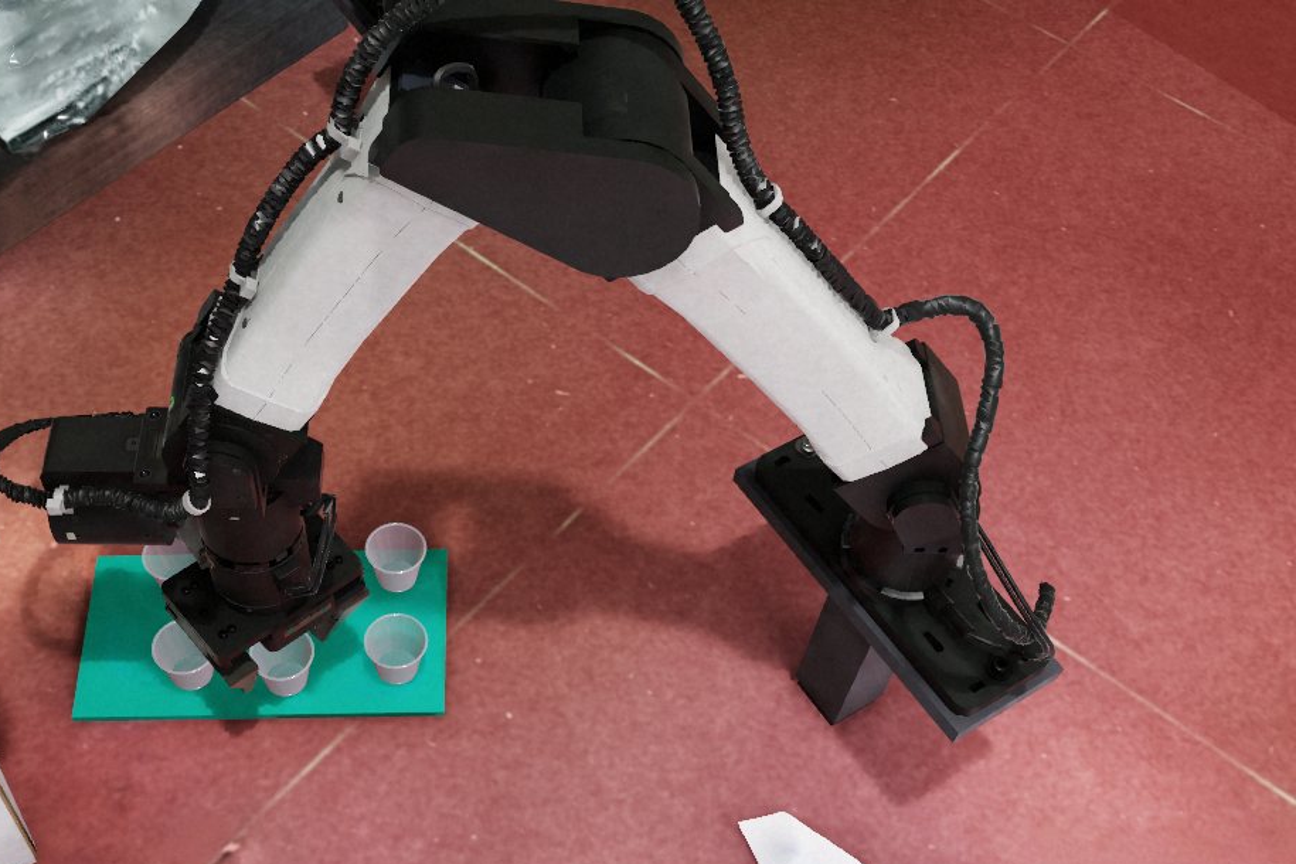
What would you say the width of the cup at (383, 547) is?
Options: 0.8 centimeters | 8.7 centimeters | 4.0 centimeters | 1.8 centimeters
4.0 centimeters
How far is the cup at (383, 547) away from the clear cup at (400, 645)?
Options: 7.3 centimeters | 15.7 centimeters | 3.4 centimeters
7.3 centimeters
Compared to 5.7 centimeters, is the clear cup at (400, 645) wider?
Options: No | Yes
No
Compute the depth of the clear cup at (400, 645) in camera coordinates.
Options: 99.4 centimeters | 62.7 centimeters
99.4 centimeters
